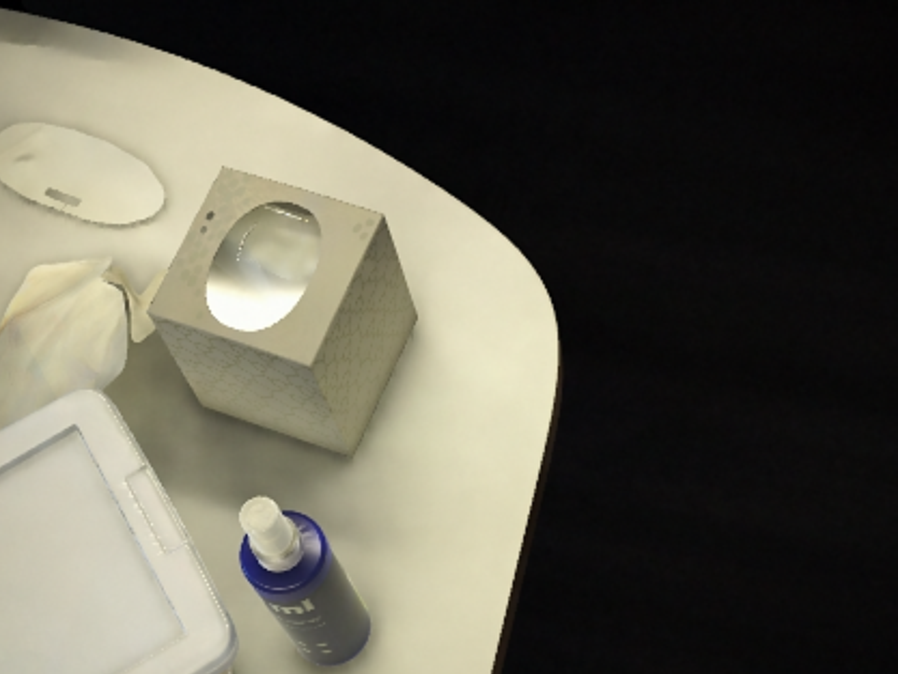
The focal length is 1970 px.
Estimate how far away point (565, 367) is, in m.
2.104
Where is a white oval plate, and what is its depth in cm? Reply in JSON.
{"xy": [95, 184], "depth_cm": 140.2}
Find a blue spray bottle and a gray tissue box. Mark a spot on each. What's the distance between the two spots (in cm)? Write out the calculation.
Blue spray bottle: at (293, 599), depth ≈ 110.5 cm
Gray tissue box: at (281, 341), depth ≈ 116.8 cm
Gap across the image ≈ 14.8 cm
Depth gap = 116.8 − 110.5 = 6.3 cm
Total distance = √(gap across the image² + depth gap²) = √(14.8² + 6.3²) = 16.1 cm
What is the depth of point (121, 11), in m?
2.429
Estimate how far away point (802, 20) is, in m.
2.227
